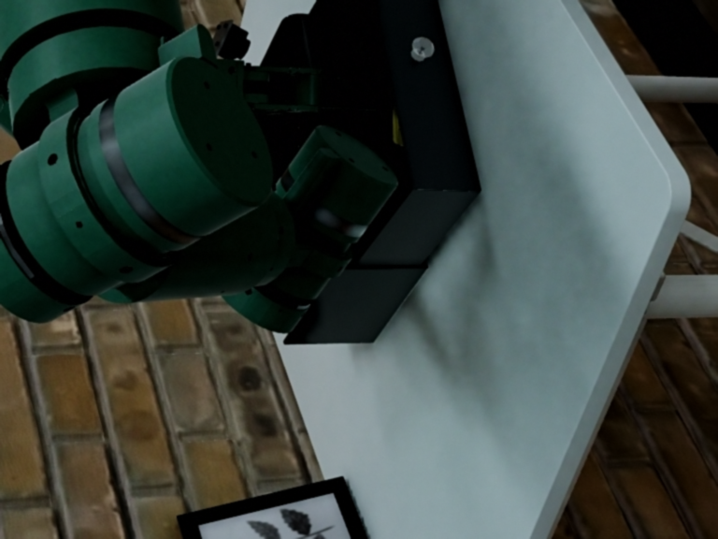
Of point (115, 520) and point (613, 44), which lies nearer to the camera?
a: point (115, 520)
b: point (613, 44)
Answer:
a
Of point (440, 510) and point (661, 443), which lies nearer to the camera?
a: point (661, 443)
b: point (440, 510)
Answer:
b
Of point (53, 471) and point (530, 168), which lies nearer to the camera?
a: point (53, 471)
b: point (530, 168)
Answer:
b
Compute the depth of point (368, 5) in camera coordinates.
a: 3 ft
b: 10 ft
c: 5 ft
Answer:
c
